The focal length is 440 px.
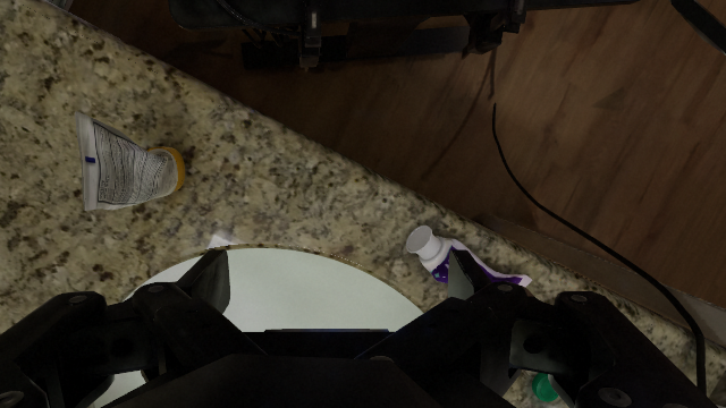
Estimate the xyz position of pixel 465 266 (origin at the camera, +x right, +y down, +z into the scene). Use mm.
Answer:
(35, 21, 148)

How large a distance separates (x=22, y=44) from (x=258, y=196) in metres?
0.246

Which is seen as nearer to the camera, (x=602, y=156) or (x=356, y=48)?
(x=356, y=48)

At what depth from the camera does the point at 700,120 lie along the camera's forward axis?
4.449 feet

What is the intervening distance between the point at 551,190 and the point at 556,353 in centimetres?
133.2

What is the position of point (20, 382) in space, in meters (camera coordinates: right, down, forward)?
(-0.064, 0.033, 0.081)

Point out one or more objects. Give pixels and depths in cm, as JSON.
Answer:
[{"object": "cord", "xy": [680, 307], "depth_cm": 53.5}]

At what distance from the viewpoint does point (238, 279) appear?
1.804 feet

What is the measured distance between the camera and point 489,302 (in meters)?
0.115

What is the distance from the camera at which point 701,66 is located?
4.373 feet

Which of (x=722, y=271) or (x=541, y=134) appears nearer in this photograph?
(x=541, y=134)

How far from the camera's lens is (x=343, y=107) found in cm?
124.1

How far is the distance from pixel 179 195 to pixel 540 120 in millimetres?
1155

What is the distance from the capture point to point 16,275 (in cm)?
41.7

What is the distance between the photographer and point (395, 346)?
0.280 ft

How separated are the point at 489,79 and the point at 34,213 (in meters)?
1.156

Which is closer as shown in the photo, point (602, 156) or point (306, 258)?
point (306, 258)

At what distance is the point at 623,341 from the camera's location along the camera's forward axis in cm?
9.5
